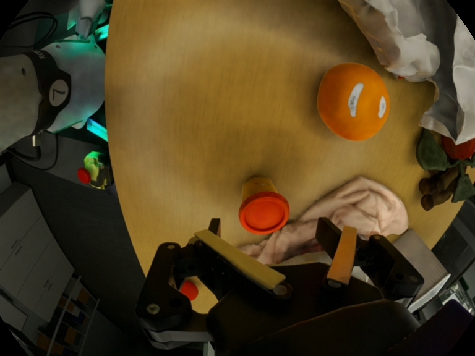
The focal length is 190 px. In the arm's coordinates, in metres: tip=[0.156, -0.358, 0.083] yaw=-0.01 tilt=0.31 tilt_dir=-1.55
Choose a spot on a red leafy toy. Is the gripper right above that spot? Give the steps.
Red leafy toy: at (433, 160)
Going straight down, the gripper lands at: (266, 209)
Offset right in the picture ≈ 0.269 m
Offset up in the picture ≈ 0.058 m
Picture right, in the arm's axes = (cos(yaw), sin(yaw)) = (cos(-0.01), sin(-0.01)) = (1.000, -0.010)
Picture up, in the arm's axes = (-sin(yaw), cos(yaw)) = (0.010, 1.000)
Move = offset right × picture right + offset up × picture up = 0.269 × (1.000, -0.010) + 0.058 × (0.010, 1.000) = (0.270, 0.055) m
Goal = tip + move = (0.156, -0.358) + (0.270, 0.055) = (0.426, -0.303) m
Length of the move = √(0.270² + 0.055²) = 0.276 m
Lined up (within 0.02 m)? 0.276 ≥ 0.02, so no
